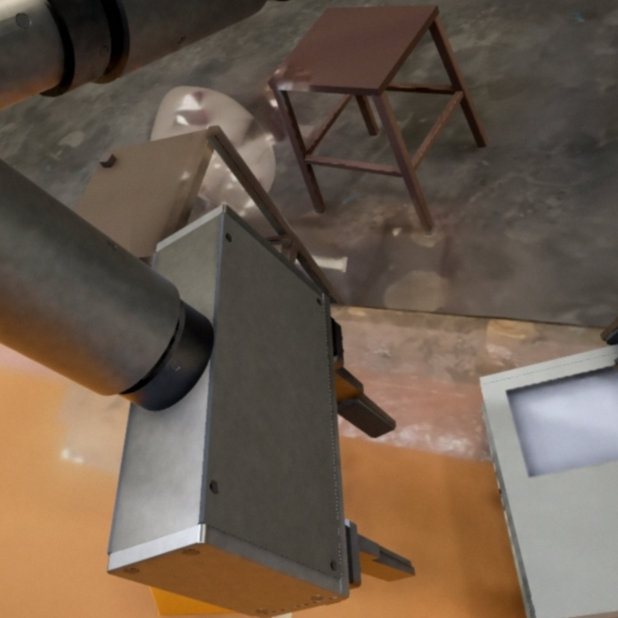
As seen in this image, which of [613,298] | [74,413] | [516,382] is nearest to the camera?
[516,382]

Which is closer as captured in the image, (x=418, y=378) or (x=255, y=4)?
(x=255, y=4)

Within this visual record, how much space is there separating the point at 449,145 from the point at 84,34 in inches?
76.03

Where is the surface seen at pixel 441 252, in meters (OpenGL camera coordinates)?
(0.366, 0.157, -1.824)

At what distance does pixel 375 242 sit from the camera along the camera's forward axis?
1940 millimetres

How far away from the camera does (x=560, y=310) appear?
1578 millimetres

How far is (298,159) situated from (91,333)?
1.794m

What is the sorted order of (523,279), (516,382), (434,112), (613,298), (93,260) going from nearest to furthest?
(93,260) < (516,382) < (613,298) < (523,279) < (434,112)

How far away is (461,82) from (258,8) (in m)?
1.614

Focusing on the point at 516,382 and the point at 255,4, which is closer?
the point at 255,4

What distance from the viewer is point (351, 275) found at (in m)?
1.899

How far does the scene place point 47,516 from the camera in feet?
1.781

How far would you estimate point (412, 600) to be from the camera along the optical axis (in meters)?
0.398

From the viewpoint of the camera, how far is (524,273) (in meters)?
1.679

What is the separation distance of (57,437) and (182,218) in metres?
0.725

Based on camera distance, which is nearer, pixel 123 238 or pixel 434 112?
pixel 123 238

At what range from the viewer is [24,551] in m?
0.531

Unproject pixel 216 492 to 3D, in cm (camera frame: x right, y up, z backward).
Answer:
(-3.0, -5.9, -21.2)

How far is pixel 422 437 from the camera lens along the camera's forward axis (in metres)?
0.458

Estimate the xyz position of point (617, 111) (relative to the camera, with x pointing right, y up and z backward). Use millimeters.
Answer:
(879, 562, -1882)

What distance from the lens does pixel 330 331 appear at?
32.9 cm

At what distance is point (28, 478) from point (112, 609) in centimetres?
16.3

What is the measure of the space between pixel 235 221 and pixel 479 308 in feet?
4.763
